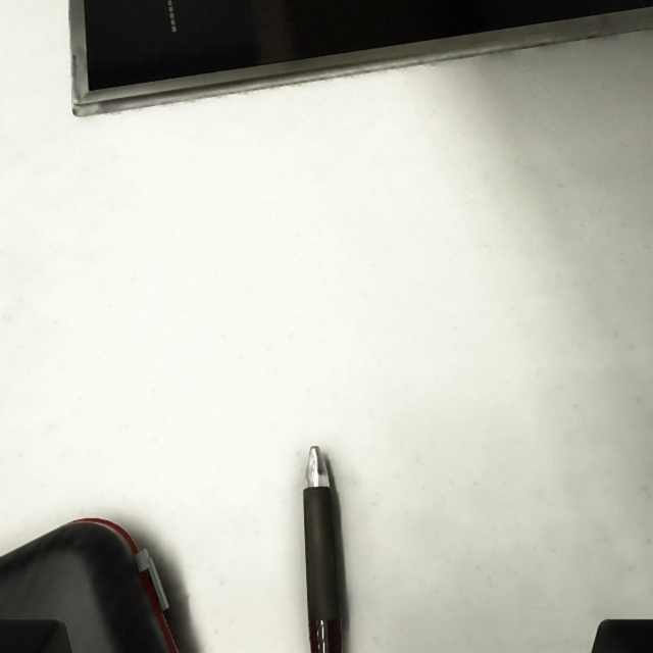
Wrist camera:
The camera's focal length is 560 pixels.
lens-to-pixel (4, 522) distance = 21.3cm.
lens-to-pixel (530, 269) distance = 26.0cm.
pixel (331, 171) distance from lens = 28.4cm.
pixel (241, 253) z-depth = 26.4cm.
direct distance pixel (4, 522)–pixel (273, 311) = 13.3cm.
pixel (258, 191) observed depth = 27.9cm.
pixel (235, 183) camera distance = 28.1cm.
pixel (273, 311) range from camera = 25.1cm.
